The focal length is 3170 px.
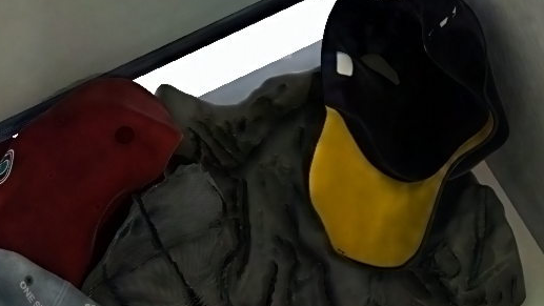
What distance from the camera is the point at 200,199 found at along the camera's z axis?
7.710ft

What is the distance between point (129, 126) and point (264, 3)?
213 mm

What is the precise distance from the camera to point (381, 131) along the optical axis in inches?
95.35

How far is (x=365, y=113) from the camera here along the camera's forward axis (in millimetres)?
2420

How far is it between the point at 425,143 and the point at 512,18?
16.9 centimetres

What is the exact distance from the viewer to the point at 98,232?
92.34 inches

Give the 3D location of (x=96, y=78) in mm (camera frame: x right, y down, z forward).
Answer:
(-135, -57, 2436)

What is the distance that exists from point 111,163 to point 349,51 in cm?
26.0

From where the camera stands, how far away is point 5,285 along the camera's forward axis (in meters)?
2.275

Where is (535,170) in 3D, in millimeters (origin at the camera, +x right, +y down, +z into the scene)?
(196, 13, 2367)

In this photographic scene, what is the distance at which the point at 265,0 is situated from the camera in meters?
2.489

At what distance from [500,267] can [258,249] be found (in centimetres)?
18.0

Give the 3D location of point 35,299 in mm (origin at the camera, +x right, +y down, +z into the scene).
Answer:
(-170, 105, 2276)

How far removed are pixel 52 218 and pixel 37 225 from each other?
0.042ft

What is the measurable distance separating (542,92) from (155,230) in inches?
11.88

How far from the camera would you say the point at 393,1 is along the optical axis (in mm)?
2451

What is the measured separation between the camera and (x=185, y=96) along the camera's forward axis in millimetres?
2412

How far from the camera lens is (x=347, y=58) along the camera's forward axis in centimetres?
244.0
